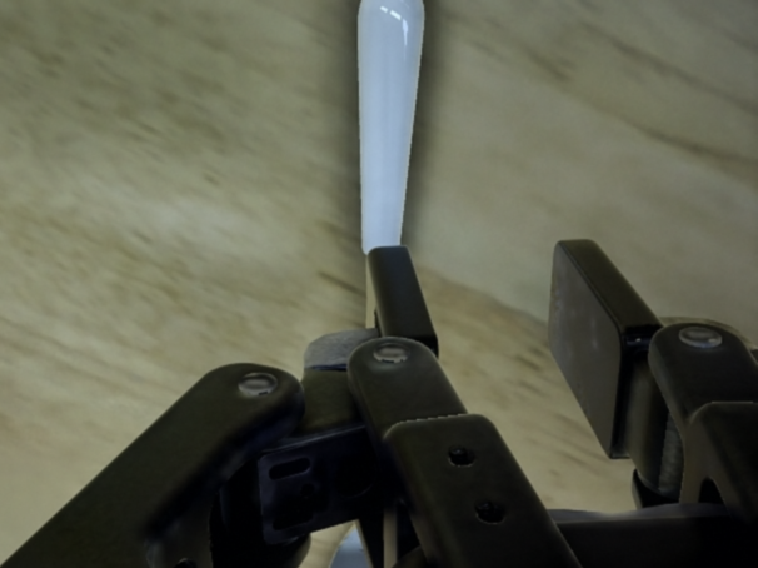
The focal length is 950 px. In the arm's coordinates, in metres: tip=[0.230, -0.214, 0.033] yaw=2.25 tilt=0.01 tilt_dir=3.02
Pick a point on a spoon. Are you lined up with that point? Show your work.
Spoon: pixel (392, 110)
Where the gripper would land: (432, 192)
Gap right in the picture: about -0.010 m
Gap up in the picture: about 0.024 m
Picture right, in the arm's axes = (cos(yaw), sin(yaw)) = (cos(2.25), sin(2.25)) = (-0.628, 0.778)
Picture up, in the arm's axes = (-sin(yaw), cos(yaw)) = (-0.778, -0.628)
Move = gap right * picture right + gap up * picture up = -0.010 * (-0.628, 0.778) + 0.024 * (-0.778, -0.628) = (-0.012, -0.023) m
New position = tip + move = (0.230, -0.214) + (-0.012, -0.023) = (0.218, -0.237) m
Distance to move = sqrt((-0.012)^2 + (-0.023)^2) = 0.026 m
Lined up (within 0.02 m)? 0.026 >= 0.02, so no
